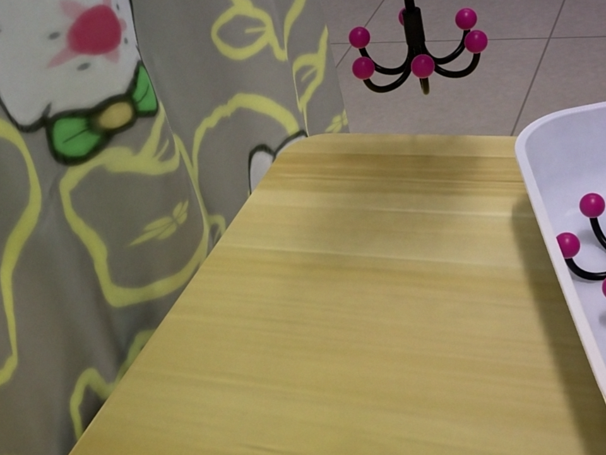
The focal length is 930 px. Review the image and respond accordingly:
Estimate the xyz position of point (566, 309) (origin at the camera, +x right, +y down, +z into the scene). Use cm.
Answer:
(19.6, 6.1, 69.3)

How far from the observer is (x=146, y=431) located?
686 millimetres

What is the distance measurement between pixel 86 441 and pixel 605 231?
0.436 meters

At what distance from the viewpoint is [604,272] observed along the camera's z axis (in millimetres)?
705

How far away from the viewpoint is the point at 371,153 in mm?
930

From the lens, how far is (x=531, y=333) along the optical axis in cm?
68.1

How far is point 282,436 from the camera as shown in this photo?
0.654m

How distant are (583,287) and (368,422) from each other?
19.7 centimetres

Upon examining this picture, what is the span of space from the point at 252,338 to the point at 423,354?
0.141 metres

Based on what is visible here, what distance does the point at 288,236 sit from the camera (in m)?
0.846

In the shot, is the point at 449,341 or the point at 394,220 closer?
the point at 449,341

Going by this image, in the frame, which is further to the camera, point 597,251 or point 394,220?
point 394,220

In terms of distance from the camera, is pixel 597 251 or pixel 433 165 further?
pixel 433 165

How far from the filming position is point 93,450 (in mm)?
683

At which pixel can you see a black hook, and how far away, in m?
[423,64], 0.762 m

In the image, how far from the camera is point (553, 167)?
78.0cm

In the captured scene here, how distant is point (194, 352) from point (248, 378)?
6.1 cm

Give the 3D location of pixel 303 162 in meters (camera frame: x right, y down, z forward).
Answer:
(0.000, -0.066, 0.945)
